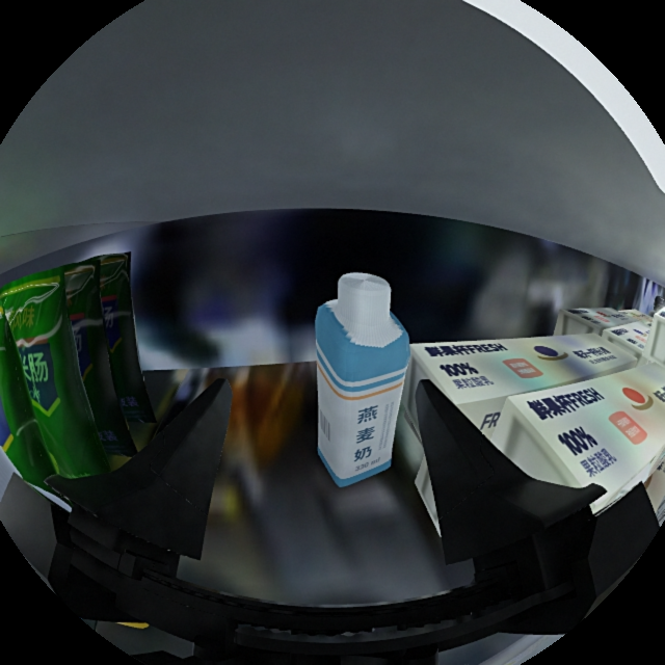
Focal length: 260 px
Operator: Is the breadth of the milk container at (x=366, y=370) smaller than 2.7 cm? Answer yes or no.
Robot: No
